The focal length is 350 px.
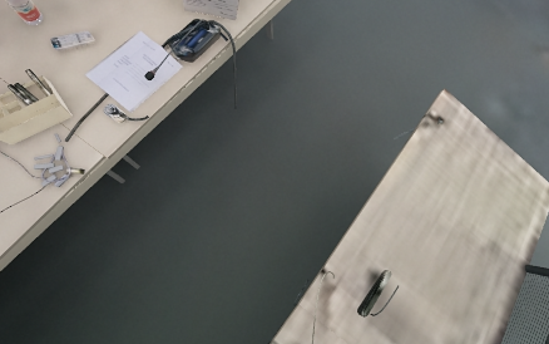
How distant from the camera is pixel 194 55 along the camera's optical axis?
152.1 cm

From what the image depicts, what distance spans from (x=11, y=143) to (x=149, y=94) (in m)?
0.487

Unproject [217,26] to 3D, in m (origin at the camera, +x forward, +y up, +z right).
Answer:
(1.555, 0.634, -0.243)

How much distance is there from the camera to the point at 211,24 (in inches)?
61.12

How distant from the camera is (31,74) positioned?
4.524 feet

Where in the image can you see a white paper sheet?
[132,82]

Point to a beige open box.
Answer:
(28, 122)

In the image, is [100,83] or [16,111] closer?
[16,111]

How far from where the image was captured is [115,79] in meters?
1.493

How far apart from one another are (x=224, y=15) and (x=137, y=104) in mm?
546

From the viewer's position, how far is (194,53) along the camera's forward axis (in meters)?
1.518

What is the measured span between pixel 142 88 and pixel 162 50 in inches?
7.13

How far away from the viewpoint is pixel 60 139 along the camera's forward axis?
1435 mm

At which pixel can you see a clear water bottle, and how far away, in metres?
[24,10], 1.401 metres

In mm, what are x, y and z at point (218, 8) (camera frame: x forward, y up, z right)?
(1545, 713, -237)

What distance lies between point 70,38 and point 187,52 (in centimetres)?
42.7

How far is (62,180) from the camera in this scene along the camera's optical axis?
1.406 metres

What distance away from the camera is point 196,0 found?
1516 millimetres

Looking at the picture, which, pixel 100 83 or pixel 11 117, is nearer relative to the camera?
pixel 11 117
